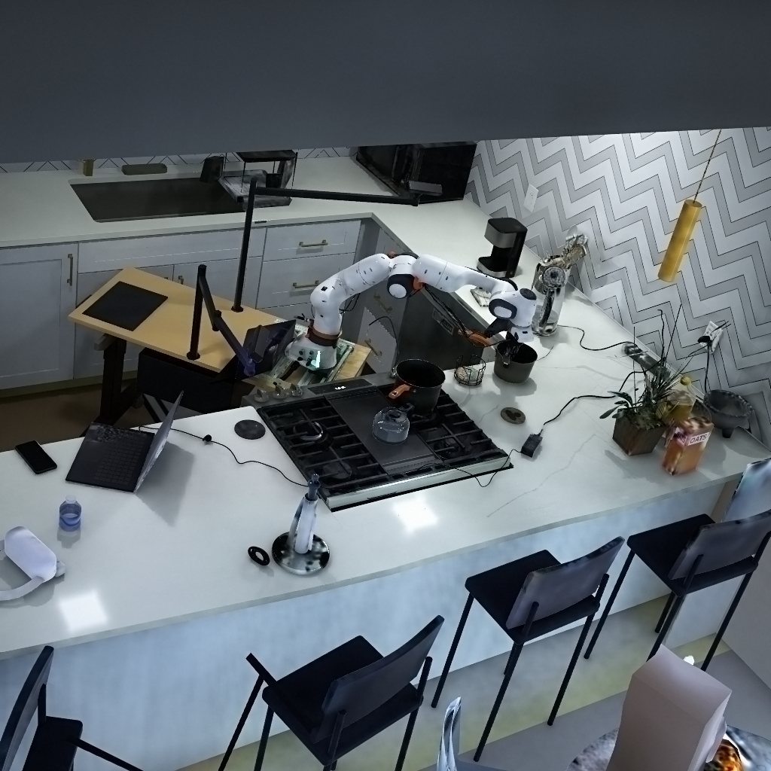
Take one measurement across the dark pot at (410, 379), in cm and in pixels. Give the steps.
Physical size ≈ 17.6 cm
Opposite edges: (395, 377), (439, 393)
Size in the image = √((439 − 395)² + (393 − 377)²) = 47 px
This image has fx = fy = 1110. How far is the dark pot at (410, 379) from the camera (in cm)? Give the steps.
Distance = focal length × physical size ÷ size in the image = 1110 × 17.6 ÷ 47 = 415.7 cm
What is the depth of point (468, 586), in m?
3.91
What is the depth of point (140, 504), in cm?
354.3
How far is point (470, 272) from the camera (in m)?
4.32
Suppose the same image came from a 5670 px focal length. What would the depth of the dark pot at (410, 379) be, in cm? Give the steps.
Distance = focal length × physical size ÷ size in the image = 5670 × 17.6 ÷ 47 = 2123.2 cm
